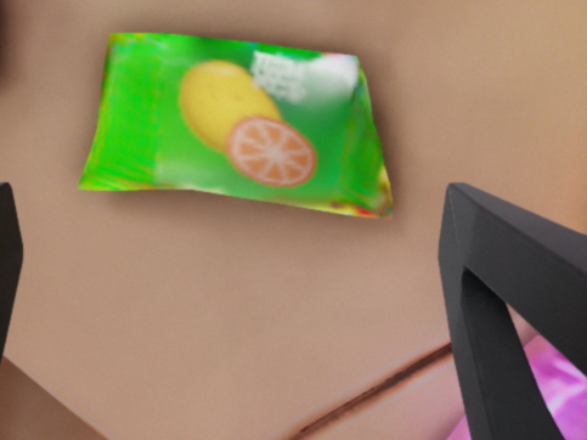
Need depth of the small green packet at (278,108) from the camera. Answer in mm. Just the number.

157

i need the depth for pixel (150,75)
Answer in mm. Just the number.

157

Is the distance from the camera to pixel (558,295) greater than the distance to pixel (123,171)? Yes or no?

no

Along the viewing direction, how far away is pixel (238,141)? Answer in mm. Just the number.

159

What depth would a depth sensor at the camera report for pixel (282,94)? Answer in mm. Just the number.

157

